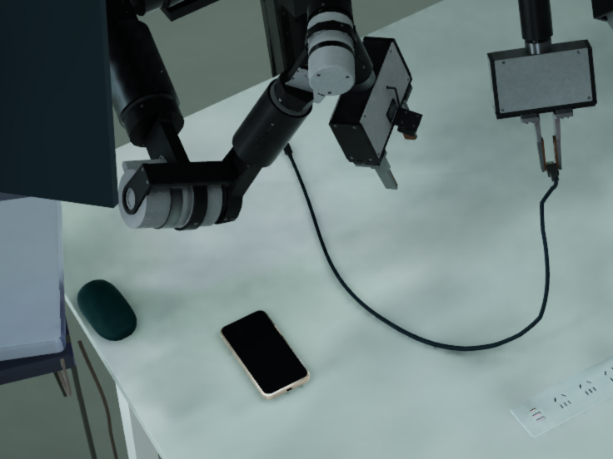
Now find how far the dark mouse seen at (106,303) is from the dark phone seen at (277,364). 0.28 m.
The black usb cable seen at (541,206): less than 4 m from camera? Reply YES or NO. YES.
Depth reading at the dark mouse seen at (106,303)? 3.14 m.
Distance of the white power strip seen at (610,379) relative to the spot at pixel (478,412)? 0.19 m.
is the dark phone seen at (277,364) further away than 1 m from cam
Reply YES or NO. YES.
Roughly how far is the black usb cable seen at (541,206) from the spot at pixel (304,239) in the actual scene? 0.42 m.
